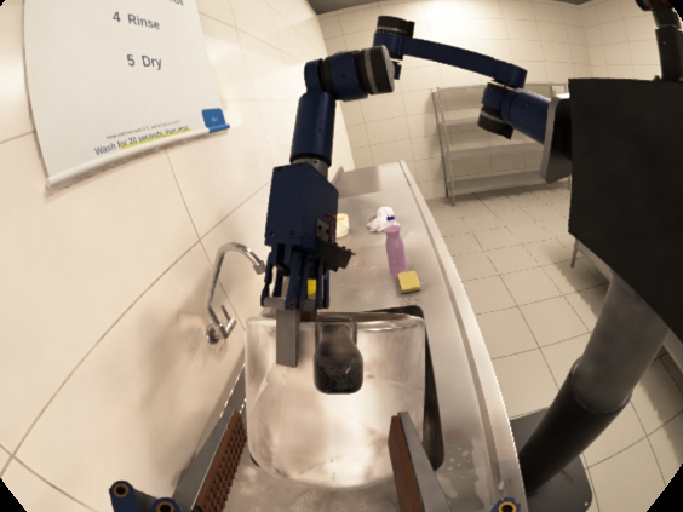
Measured against the claw, the spot at [386, 355] lies right.
Centering the claw on the spot at [329, 421] means moving it zero centimetres to the right and eleven centimetres down.
To center the chrome wall tap spout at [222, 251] on the tool axis, the gripper moves nineteen centimetres to the left and one centimetre up.
The distance separating the silver pot at [297, 423] from the fingertips is sixteen centimetres.
